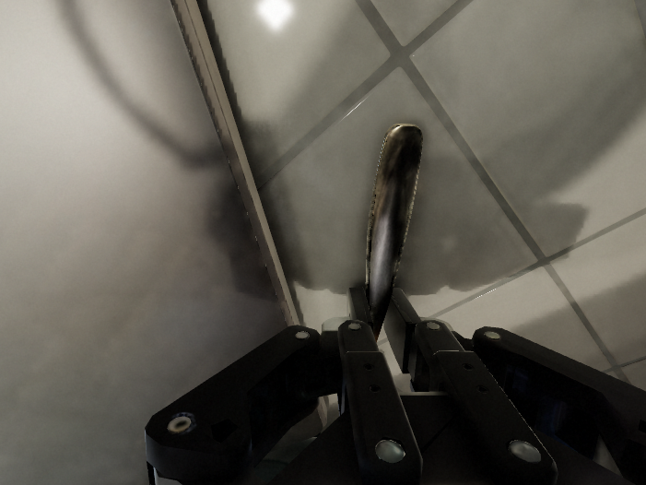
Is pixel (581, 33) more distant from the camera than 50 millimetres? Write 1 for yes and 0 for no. 1
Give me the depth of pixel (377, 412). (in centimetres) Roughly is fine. 8 centimetres.
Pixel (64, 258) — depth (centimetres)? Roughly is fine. 11 centimetres.
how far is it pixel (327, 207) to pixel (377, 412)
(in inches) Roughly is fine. 3 inches.
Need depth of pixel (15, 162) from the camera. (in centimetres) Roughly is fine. 9 centimetres.
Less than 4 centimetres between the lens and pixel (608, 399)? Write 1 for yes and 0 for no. 0
